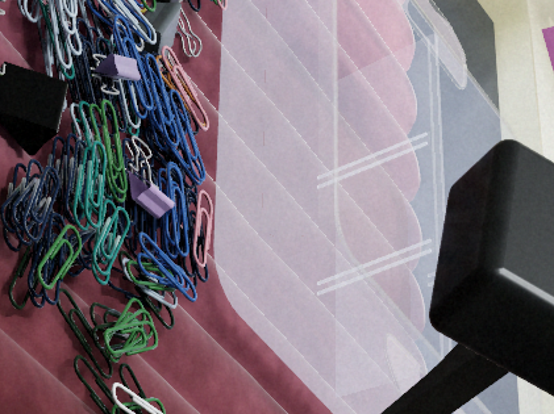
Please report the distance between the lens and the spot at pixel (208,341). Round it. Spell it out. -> seventy centimetres
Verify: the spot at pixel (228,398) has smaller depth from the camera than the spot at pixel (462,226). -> no
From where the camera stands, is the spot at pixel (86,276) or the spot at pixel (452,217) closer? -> the spot at pixel (452,217)
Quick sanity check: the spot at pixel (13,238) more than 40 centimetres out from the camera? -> yes
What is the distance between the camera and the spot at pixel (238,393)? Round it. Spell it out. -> seventy-one centimetres
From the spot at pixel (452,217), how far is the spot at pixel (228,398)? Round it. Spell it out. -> twenty-two centimetres
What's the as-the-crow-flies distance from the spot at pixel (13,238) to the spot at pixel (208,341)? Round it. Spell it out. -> ten centimetres
